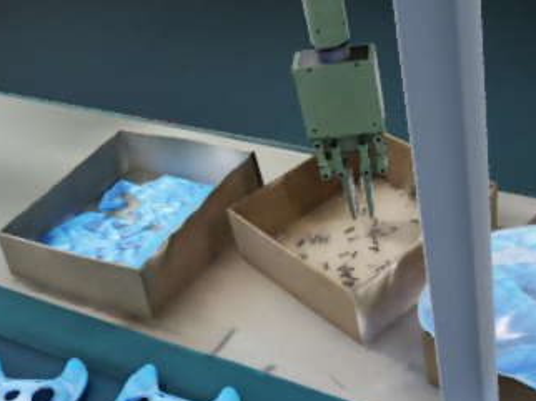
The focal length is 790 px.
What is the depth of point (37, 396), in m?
0.92
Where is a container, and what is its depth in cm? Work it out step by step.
Position in the image: (157, 243)
Edges: (58, 289), (228, 146)
Apparent size = √((228 − 58)² + (289 − 146)²) = 222 px
Real size ≈ 29.7 cm
Distance from the camera = focal length × real size / apparent size = 790 × 29.7 / 222 = 105.7 cm
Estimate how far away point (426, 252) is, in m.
0.58
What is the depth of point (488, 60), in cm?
281.5
